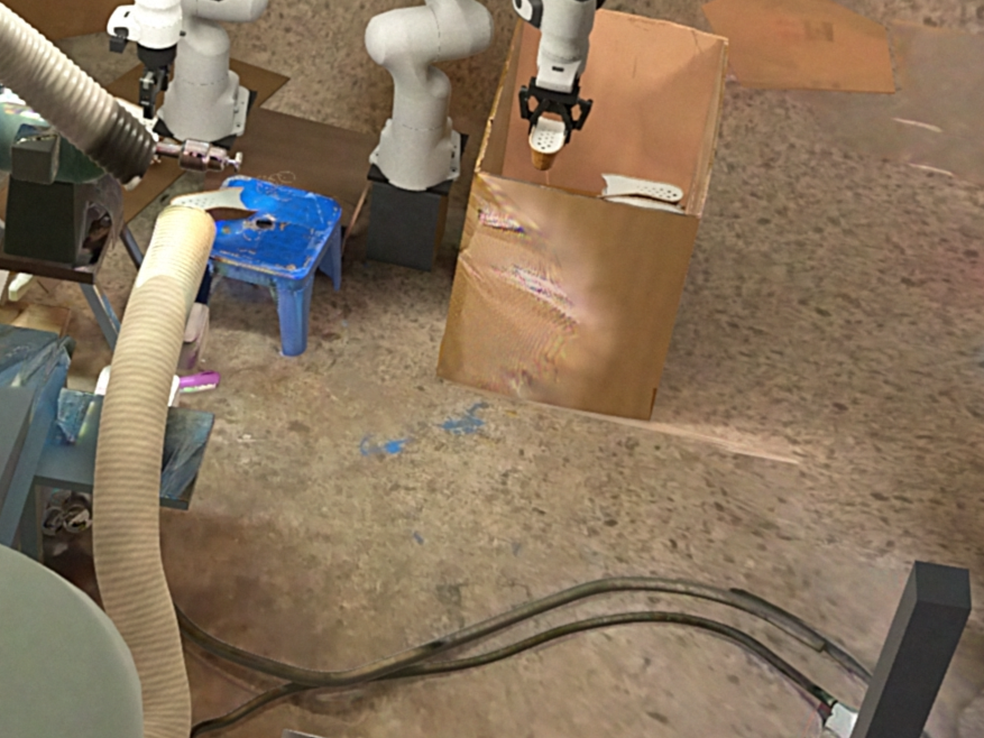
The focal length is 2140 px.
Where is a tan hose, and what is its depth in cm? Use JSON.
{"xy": [139, 377], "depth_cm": 351.5}
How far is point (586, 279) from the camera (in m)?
3.953
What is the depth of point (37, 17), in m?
4.956
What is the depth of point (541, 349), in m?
4.085
